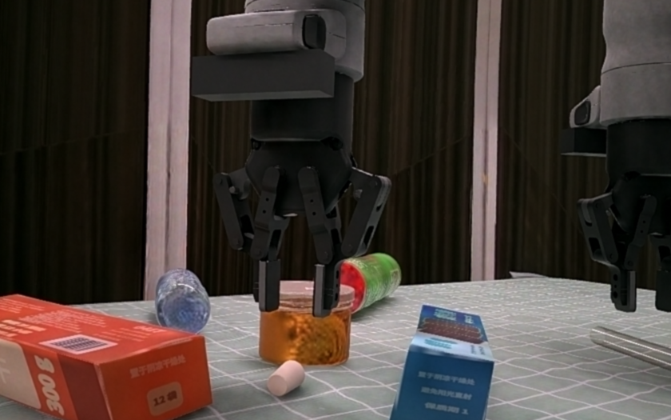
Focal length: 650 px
Out of pixel column 430, row 229 and the blue cookie box at column 427, row 379, closest to the camera is the blue cookie box at column 427, row 379.
The distance from the camera to the orange box at column 59, row 353 is 38 cm.
The pale pink cap at column 286, row 380 appears at a camera distance of 45 cm.
The camera's distance to pixel column 537, row 154 is greater than its distance to pixel column 170, row 217 by 41 cm.
